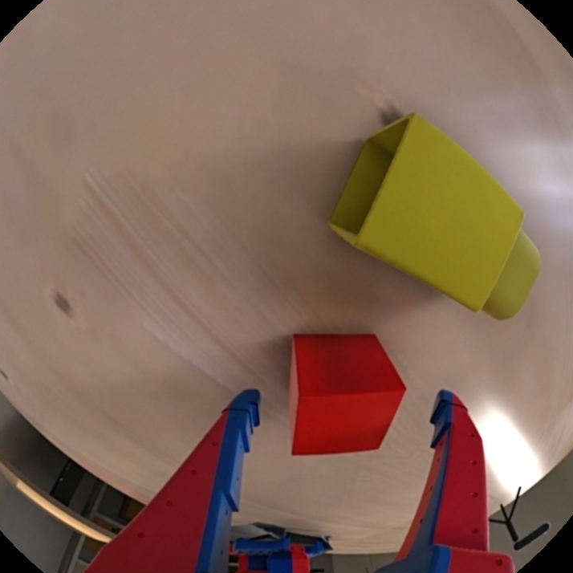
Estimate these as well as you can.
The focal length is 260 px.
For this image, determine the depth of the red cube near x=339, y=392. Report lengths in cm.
6.1
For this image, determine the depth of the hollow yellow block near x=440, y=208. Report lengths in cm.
4.4
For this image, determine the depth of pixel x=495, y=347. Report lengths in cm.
9.7
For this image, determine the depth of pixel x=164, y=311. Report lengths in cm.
8.5
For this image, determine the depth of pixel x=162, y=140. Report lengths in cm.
6.4
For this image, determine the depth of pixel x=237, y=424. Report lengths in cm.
6.0
